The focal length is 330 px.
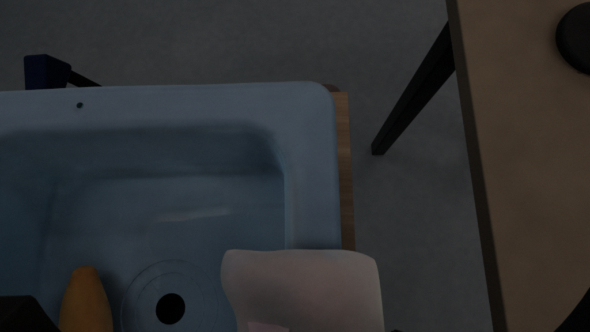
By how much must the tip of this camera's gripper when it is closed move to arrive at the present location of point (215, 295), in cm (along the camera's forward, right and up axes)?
(6.2, -5.5, -0.4)

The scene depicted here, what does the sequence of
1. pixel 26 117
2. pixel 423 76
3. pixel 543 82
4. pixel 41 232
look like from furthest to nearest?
pixel 423 76
pixel 543 82
pixel 41 232
pixel 26 117

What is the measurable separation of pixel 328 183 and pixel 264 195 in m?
0.068

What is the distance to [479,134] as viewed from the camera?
28.1 centimetres

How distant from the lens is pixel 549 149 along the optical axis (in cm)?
27.6

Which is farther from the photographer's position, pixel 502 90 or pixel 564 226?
pixel 502 90

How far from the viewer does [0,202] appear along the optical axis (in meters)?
0.194

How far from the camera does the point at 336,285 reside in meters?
0.138

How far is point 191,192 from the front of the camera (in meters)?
0.223

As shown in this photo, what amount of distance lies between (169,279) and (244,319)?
0.306ft

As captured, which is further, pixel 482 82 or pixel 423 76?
pixel 423 76

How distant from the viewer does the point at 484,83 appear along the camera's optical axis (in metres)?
0.291

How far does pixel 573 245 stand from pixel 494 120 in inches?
4.48

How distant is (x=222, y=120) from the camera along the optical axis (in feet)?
0.574

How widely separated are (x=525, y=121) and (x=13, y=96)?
0.365m

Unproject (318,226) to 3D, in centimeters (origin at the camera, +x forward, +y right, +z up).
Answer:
(16.0, 1.1, -2.9)

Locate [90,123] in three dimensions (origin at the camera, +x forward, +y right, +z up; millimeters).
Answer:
(178, -110, 23)

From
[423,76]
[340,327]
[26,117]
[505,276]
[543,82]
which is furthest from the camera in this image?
[423,76]

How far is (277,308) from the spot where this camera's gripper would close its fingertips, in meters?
0.024

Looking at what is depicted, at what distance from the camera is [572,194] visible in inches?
10.50

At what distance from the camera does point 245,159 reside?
21.4 cm

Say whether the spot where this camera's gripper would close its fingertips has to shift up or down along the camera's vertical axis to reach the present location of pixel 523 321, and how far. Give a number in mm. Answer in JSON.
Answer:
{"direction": "down", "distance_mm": 39}

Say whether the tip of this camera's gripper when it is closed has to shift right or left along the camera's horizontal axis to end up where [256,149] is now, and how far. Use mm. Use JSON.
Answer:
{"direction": "left", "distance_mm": 29}

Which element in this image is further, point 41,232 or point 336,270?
point 41,232

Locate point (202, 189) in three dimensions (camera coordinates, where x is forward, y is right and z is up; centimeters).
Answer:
(22.3, -6.2, -1.6)

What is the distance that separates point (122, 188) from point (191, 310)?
93 mm

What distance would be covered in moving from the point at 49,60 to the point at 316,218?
0.222 metres
